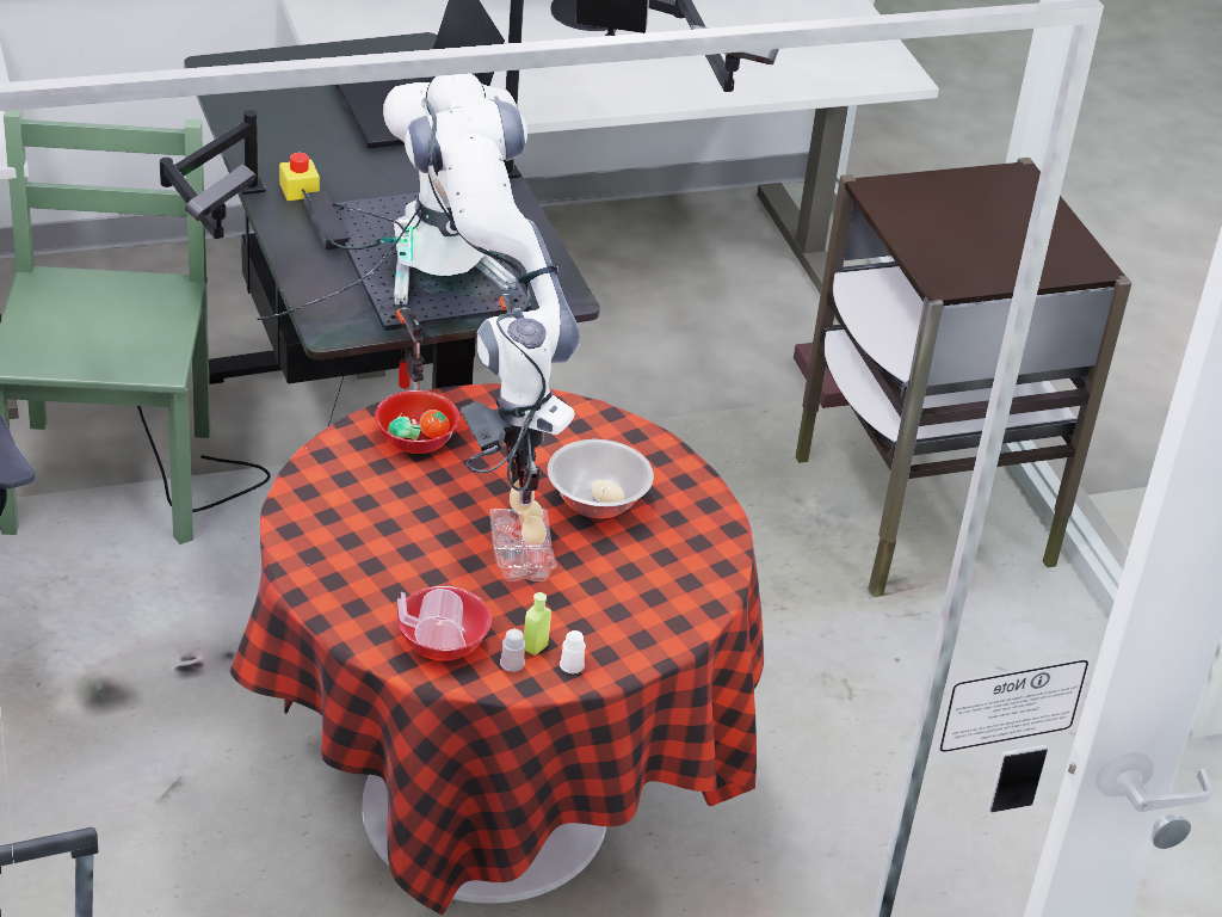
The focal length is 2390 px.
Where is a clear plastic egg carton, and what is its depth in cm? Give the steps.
Pixel: (519, 554)
Endpoints: (494, 547), (551, 541)
Span in pixels = √((551 − 494)² + (547 − 541)²) = 57 px
Real span ≈ 10.5 cm
Depth = focal length × real span / span in pixels = 2390 × 10.5 / 57 = 440.3 cm
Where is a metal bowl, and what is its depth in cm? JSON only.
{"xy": [567, 466], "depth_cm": 451.5}
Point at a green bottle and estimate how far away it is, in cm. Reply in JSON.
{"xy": [541, 625], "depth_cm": 412.4}
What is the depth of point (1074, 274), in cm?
514.1
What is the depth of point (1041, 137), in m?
5.64
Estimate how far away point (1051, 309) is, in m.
5.13
